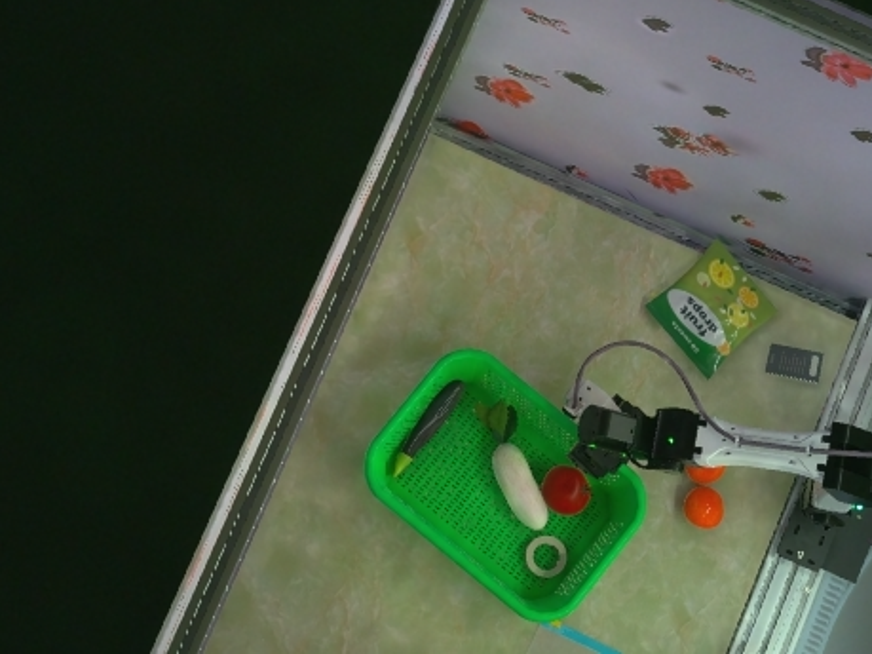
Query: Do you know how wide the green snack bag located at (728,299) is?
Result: around 0.15 meters
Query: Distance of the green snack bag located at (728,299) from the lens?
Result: around 3.57 meters
